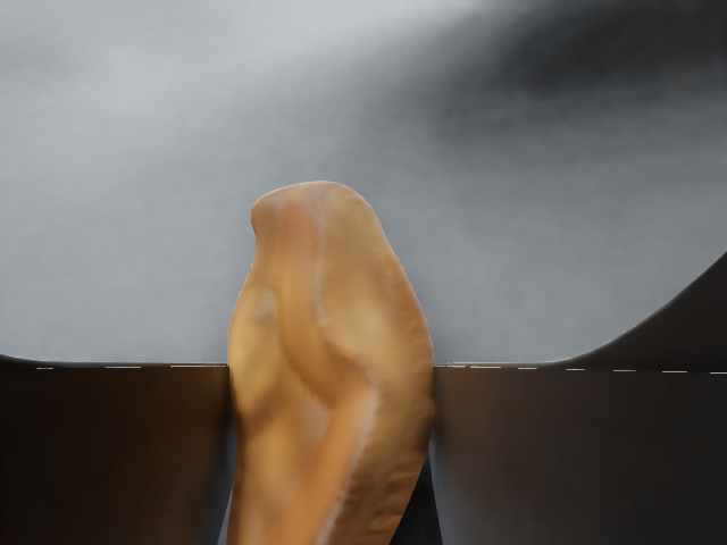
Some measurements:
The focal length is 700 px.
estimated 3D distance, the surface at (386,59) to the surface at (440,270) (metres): 0.07
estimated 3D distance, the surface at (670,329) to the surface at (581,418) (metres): 0.01
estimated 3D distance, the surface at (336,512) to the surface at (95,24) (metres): 0.17
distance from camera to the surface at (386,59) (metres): 0.18
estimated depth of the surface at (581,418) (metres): 0.04
